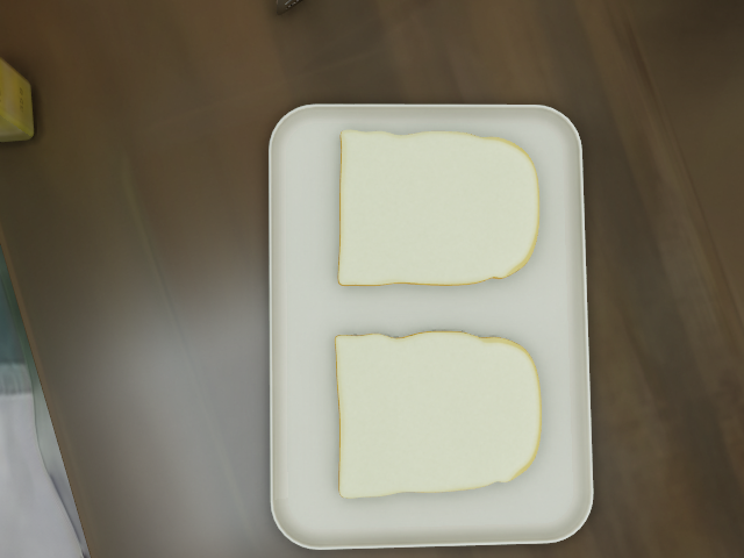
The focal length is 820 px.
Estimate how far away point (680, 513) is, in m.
0.585
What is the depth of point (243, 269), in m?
0.580
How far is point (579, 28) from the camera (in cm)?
60.7
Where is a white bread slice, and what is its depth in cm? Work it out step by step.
Pixel: (492, 214)
Edge pixels: (339, 207), (539, 210)
Size in the image = sqrt((539 - 339)^2 + (210 - 207)^2) = 200 px
Real size ≈ 14.0 cm
Depth = focal length * real size / size in the image = 820 * 14.0 / 200 = 57.4 cm
